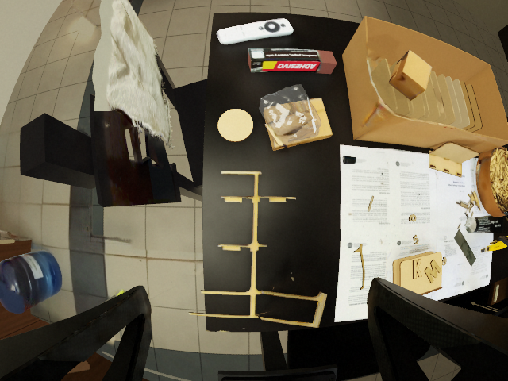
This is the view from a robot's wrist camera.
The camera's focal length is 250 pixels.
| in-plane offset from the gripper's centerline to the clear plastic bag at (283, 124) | right by 43 millimetres / up by 51 millimetres |
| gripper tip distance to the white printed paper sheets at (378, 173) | 367 millimetres |
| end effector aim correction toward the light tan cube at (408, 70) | right by 230 millimetres / up by 146 millimetres |
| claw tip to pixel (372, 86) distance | 301 millimetres |
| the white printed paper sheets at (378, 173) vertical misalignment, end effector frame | down by 25 millimetres |
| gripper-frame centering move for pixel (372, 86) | right by 157 millimetres / up by 109 millimetres |
